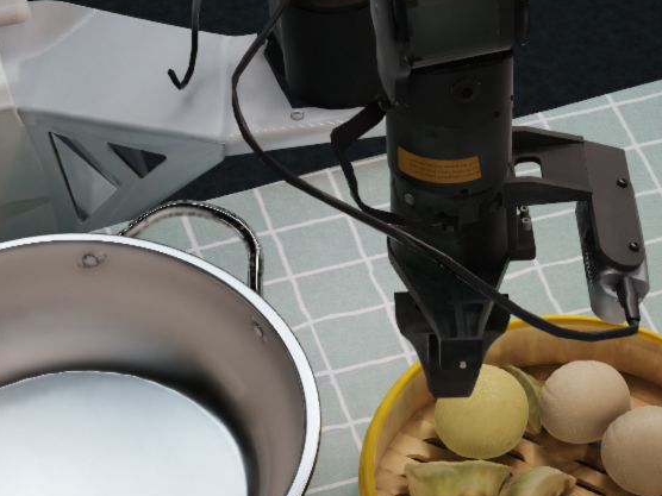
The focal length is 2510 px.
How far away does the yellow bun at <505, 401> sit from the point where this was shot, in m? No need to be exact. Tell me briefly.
Estimated at 1.3m.
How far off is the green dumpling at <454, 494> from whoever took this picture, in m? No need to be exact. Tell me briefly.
Close to 1.3m.
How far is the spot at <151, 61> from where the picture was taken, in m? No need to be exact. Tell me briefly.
About 1.6m from the camera.
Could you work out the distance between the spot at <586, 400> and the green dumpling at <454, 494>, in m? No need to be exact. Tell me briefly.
roughly 0.1m
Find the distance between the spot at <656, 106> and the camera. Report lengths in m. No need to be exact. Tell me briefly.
It's roughly 1.6m from the lens.
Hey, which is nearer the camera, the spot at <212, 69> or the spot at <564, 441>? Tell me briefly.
It's the spot at <564, 441>.
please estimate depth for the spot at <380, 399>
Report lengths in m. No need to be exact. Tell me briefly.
Maybe 1.4m.
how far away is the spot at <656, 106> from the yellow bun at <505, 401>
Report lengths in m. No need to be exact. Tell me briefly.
Best guess: 0.3m.
